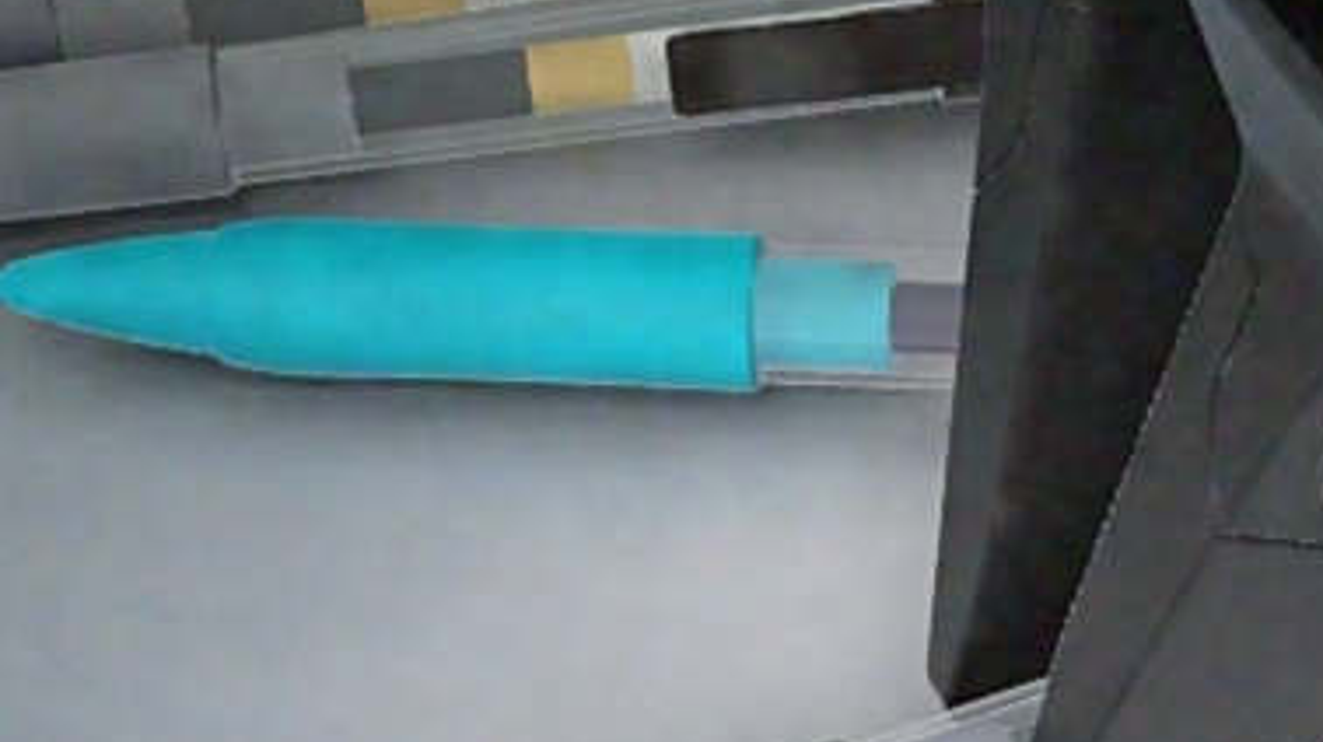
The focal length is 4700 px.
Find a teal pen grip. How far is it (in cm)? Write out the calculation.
Pixel: (320, 267)
Edges: (379, 377), (385, 220)
Apparent span = √((385 − 379)² + (377 − 220)²) = 157 px
Physical span ≈ 1.2 cm
Depth = focal length × physical span / apparent span = 4700 × 1.2 / 157 = 35.9 cm
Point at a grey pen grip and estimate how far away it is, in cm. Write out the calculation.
Pixel: (124, 117)
Edges: (100, 59), (118, 206)
Apparent span = √((118 − 100)² + (206 − 59)²) = 148 px
Physical span ≈ 1.1 cm
Depth = focal length × physical span / apparent span = 4700 × 1.1 / 148 = 34.9 cm
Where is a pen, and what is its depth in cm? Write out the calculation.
Pixel: (488, 82)
Edges: (598, 5), (614, 136)
Apparent span = √((614 − 598)² + (136 − 5)²) = 132 px
Physical span ≈ 1.0 cm
Depth = focal length × physical span / apparent span = 4700 × 1.0 / 132 = 35.6 cm
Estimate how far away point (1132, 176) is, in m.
0.290
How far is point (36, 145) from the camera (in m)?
0.362
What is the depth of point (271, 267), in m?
0.348
